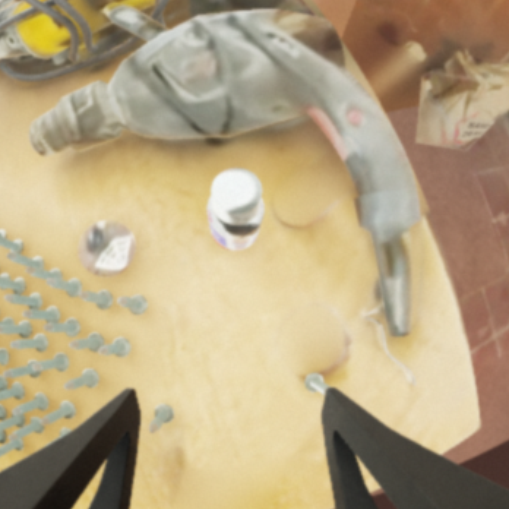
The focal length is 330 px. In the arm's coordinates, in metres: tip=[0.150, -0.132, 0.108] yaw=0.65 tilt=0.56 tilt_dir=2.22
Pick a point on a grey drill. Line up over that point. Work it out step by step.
Grey drill: at (192, 95)
Going straight down, the gripper lands at: (230, 364)
Gap right in the picture ≈ -0.025 m
Gap up in the picture ≈ 0.164 m
Picture right, in the arm's axes = (cos(yaw), sin(yaw)) = (cos(0.65), sin(0.65)) = (0.796, 0.605)
Picture up, in the arm's axes = (-sin(yaw), cos(yaw)) = (-0.605, 0.796)
Move = gap right × picture right + gap up × picture up = -0.025 × (0.796, 0.605) + 0.164 × (-0.605, 0.796) = (-0.119, 0.115) m
Target = tip + move = (0.150, -0.132) + (-0.119, 0.115) = (0.031, -0.017) m
Length of the move = √((-0.119)² + 0.115²) = 0.165 m
Lined up to begin with (within 0.02 m)? 0.165 ≥ 0.02, so no
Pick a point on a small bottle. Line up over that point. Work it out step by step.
Small bottle: at (236, 236)
Going straight down, the gripper lands at: (230, 364)
Gap right in the picture ≈ 0.003 m
Gap up in the picture ≈ 0.078 m
Picture right, in the arm's axes = (cos(yaw), sin(yaw)) = (cos(0.65), sin(0.65)) = (0.796, 0.605)
Picture up, in the arm's axes = (-sin(yaw), cos(yaw)) = (-0.605, 0.796)
Move = gap right × picture right + gap up × picture up = 0.003 × (0.796, 0.605) + 0.078 × (-0.605, 0.796) = (-0.045, 0.064) m
Target = tip + move = (0.150, -0.132) + (-0.045, 0.064) = (0.105, -0.068) m
Length of the move = √((-0.045)² + 0.064²) = 0.078 m
Lined up to begin with (within 0.02 m)? 0.078 ≥ 0.02, so no
